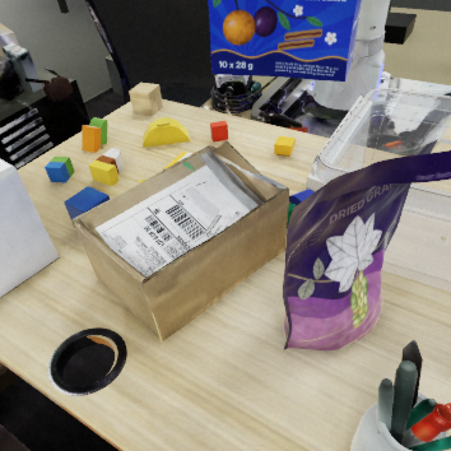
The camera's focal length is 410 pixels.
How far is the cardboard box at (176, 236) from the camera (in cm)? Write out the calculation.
Real size ~ 25.8 cm
Edges: (107, 289), (261, 173)
Size in the image = sqrt((261 - 107)**2 + (289 - 173)**2) = 193 px
Depth = focal length * real size / size in the image = 410 * 25.8 / 193 = 54.8 cm
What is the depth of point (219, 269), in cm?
51.4
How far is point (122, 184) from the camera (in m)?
0.76
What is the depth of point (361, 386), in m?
0.45
